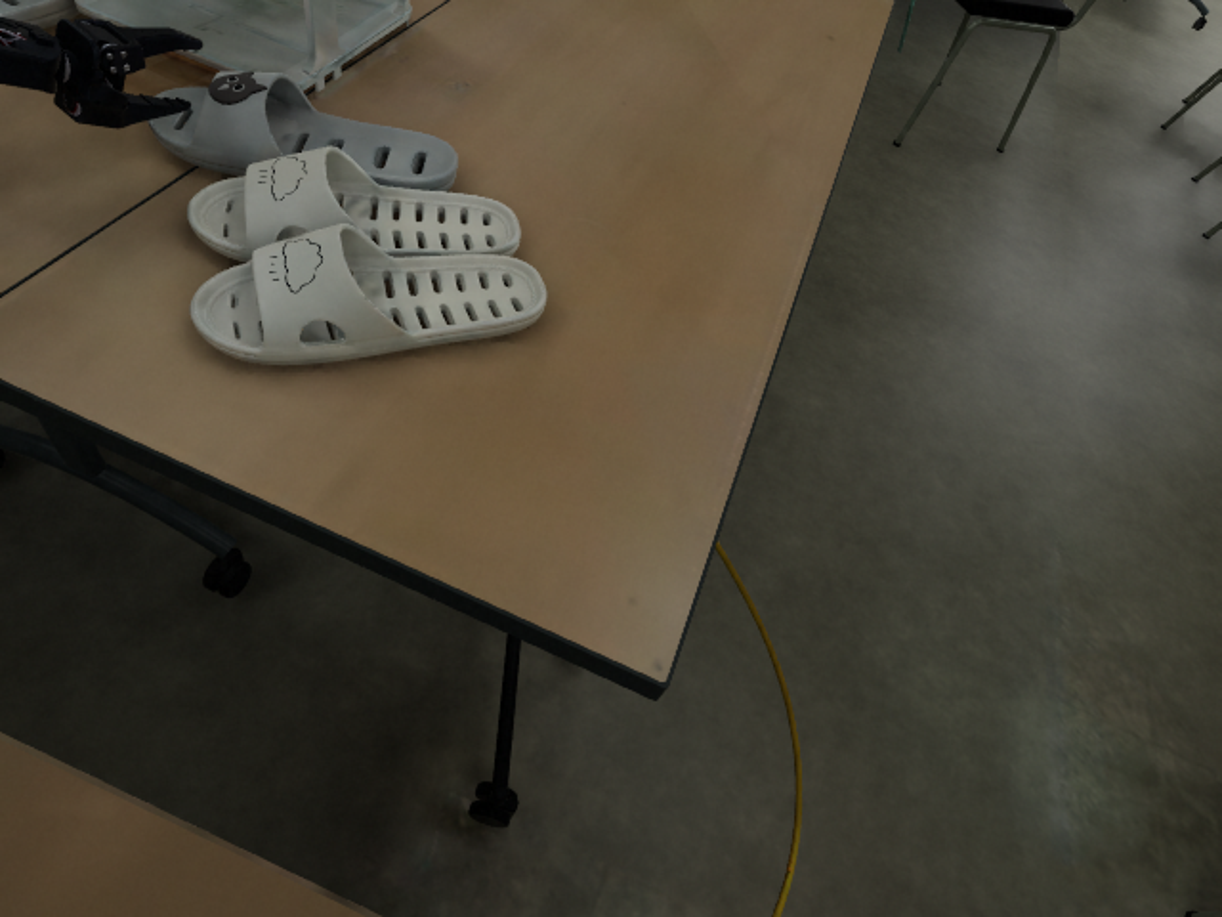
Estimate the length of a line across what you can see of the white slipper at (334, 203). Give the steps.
True size: about 25.2 cm
Edge pixels: (187, 208), (492, 199)
Size in the image = sqrt((492 - 187)^2 + (208 - 199)^2) = 305 px
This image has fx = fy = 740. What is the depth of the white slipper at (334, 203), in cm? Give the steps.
Depth = focal length * true size / size in the image = 740 * 25.2 / 305 = 61.1 cm
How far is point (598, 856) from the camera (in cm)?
105.8
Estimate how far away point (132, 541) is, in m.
1.178
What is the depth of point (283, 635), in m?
1.144
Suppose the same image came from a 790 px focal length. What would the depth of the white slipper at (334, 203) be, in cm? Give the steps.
Depth = focal length * true size / size in the image = 790 * 25.2 / 305 = 65.3 cm
